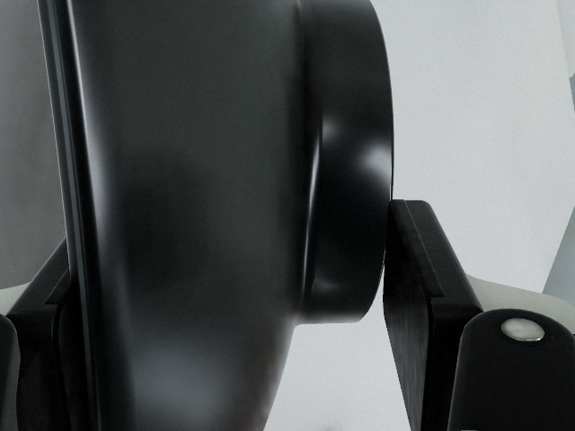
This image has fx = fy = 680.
**Question:** Can you tell how far the point at (x=353, y=101) is from the camera (cm)?
**Answer:** 14.8 centimetres.

**Question:** Find the distance between the point at (x=463, y=211) and the point at (x=367, y=114). Use cm.
**Answer:** 47.8 centimetres.

**Question:** How far is the point at (x=258, y=232) located from the point at (x=332, y=157) (cm)?
**Answer:** 3.5 centimetres.

